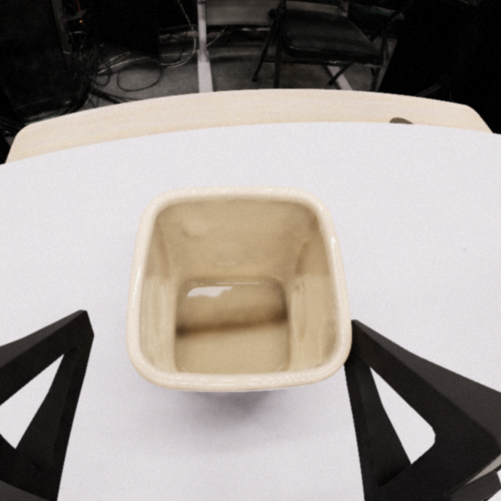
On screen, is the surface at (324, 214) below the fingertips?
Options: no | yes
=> no
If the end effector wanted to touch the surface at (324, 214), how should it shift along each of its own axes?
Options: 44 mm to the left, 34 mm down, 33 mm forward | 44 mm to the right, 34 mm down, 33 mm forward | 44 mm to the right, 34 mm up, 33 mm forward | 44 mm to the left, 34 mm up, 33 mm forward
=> 44 mm to the right, 34 mm up, 33 mm forward
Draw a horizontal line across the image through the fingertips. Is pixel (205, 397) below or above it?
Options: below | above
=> below
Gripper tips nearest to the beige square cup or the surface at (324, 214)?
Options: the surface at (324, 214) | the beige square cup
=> the surface at (324, 214)
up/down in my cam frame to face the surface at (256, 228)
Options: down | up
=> up
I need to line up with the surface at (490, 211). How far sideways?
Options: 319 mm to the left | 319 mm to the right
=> 319 mm to the right
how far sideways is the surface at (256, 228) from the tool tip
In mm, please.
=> 18 mm to the right
